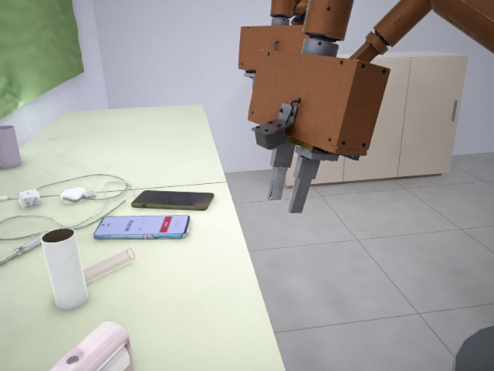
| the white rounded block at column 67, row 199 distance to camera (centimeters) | 86.9 |
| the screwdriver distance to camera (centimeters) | 70.8 |
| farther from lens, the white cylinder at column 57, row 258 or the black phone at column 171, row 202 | black phone |
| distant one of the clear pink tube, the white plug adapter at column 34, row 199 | white plug adapter |
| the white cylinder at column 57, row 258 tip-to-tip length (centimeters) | 10.7 |
